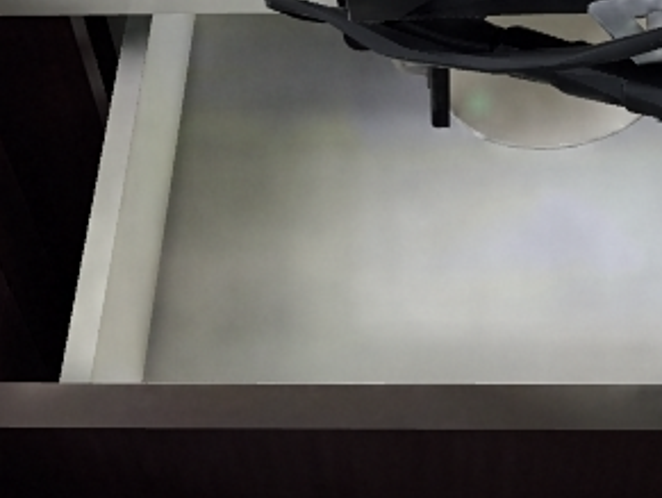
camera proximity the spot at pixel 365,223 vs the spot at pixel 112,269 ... The spot at pixel 112,269
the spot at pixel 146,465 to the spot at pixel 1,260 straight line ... 0.226 m
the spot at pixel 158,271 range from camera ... 0.720 m
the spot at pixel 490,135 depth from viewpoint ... 0.506 m
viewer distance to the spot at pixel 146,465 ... 0.575 m
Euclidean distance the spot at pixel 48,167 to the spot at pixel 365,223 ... 0.181 m
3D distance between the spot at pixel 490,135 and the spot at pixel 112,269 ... 0.198 m
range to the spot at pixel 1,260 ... 0.760 m
